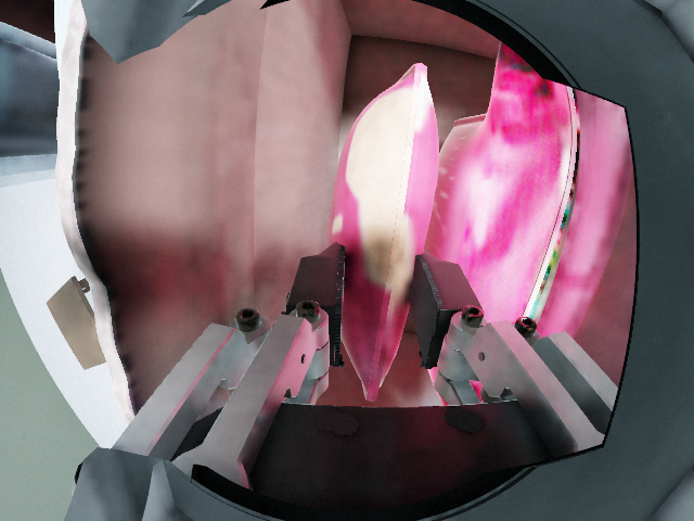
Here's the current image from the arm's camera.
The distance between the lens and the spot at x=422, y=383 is 7.4 inches.
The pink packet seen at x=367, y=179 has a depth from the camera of 4.2 inches.
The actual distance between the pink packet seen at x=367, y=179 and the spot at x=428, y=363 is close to 2.4 inches.
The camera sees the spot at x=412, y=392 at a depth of 7.0 inches.
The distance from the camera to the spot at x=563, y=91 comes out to 2.9 inches.
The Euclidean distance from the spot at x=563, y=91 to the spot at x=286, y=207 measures 4.1 inches.
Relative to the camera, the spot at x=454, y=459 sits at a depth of 1.5 inches.
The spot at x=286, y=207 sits 4.7 inches from the camera.
